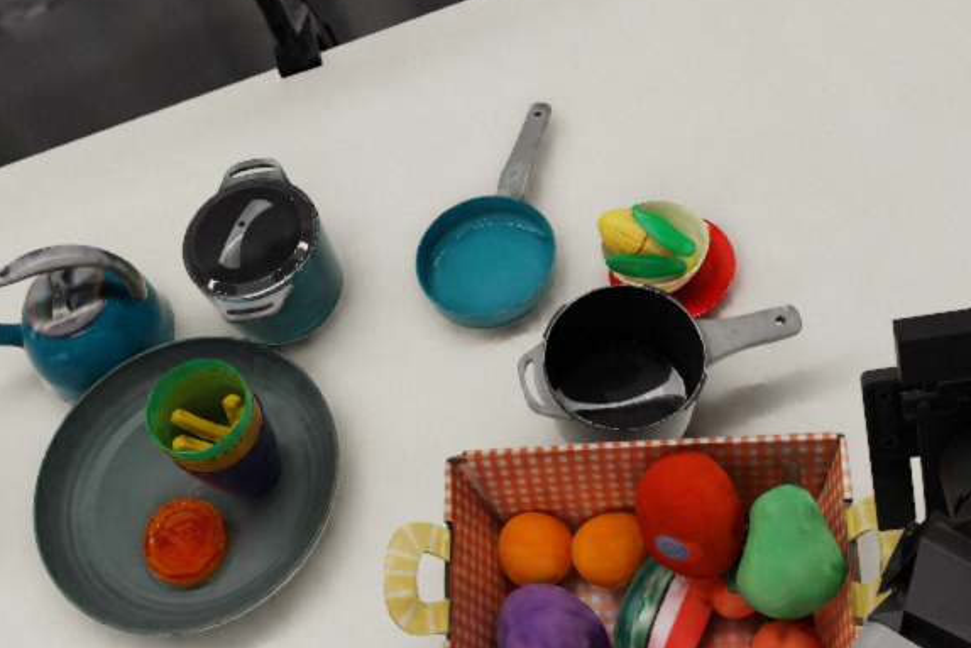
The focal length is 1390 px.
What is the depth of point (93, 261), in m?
1.08
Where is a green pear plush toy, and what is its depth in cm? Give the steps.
Location: (790, 521)
Edges: (755, 500), (810, 613)
Size in the image = √((810 − 755)² + (613 − 500)²) = 126 px
Actual size ≈ 7.9 cm
Depth = focal length × actual size ÷ size in the image = 1390 × 7.9 ÷ 126 = 87.2 cm
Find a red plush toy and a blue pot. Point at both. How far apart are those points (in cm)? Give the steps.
Red plush toy: at (692, 521), depth ≈ 89.1 cm
Blue pot: at (296, 302), depth ≈ 109.3 cm
Gap across the image ≈ 32.4 cm
Depth gap = 109.3 − 89.1 = 20.2 cm
Distance = √(gap across the image² + depth gap²) = √(32.4² + 20.2²) = 38.2 cm
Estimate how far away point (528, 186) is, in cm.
115.9
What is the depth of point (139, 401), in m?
1.14
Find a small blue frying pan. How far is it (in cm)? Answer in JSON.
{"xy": [496, 236], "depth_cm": 114.2}
